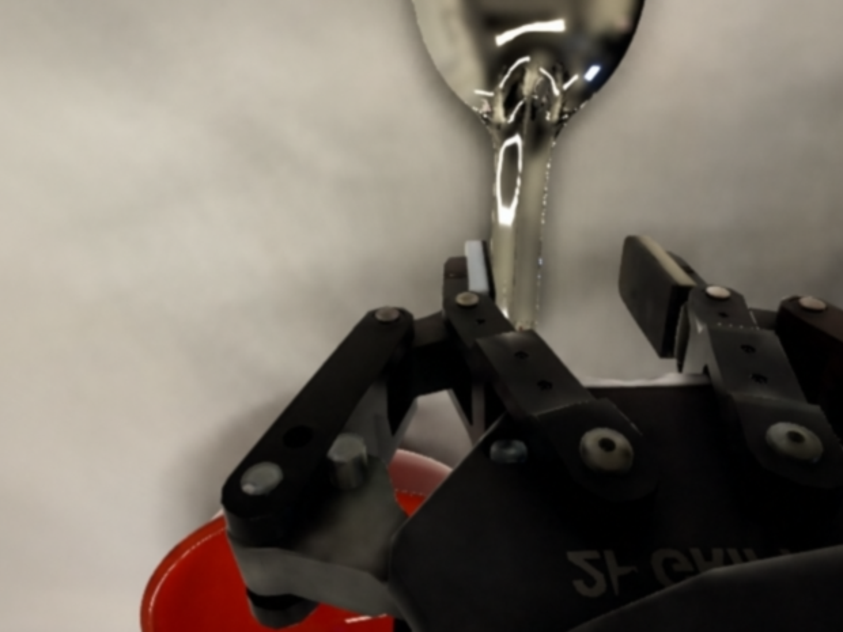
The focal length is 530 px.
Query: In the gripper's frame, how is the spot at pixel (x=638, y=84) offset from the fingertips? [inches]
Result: In the end effector's own frame, reaching the spot at pixel (x=638, y=84) takes a move of 1.2 inches to the right, 2.0 inches up and 1.2 inches forward.
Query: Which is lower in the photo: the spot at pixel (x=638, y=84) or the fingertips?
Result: The fingertips are lower in the photo.
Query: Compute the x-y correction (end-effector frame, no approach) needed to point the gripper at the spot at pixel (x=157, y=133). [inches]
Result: 5.1 inches to the left and 1.5 inches up in the end effector's frame.
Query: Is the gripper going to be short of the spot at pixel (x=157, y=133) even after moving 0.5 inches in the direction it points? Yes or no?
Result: Yes.
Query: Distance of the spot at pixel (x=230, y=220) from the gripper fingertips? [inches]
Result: Distance is 4.6 inches.
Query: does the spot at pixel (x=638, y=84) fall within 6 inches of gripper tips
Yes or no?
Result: Yes.
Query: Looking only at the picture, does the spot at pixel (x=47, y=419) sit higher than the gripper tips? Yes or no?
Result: No.
